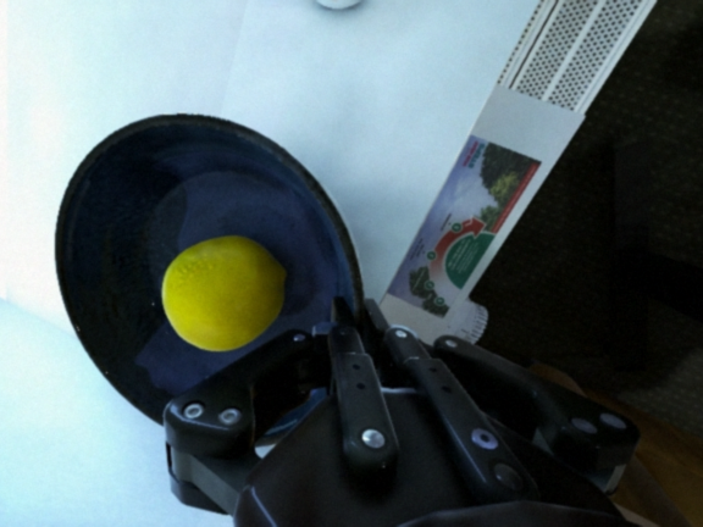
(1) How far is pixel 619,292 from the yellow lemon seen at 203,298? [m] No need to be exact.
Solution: 1.06 m.
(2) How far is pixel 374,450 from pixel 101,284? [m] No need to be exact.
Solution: 0.20 m.
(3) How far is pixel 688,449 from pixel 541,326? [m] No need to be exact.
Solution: 0.40 m.
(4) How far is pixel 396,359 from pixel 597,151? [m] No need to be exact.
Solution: 1.02 m.
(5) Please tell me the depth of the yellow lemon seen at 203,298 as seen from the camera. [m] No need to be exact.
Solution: 0.15 m.
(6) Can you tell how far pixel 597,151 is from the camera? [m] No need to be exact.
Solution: 0.88 m.
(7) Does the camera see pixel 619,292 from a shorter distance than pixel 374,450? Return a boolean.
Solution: False
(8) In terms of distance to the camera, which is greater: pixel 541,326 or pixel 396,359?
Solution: Pixel 541,326.
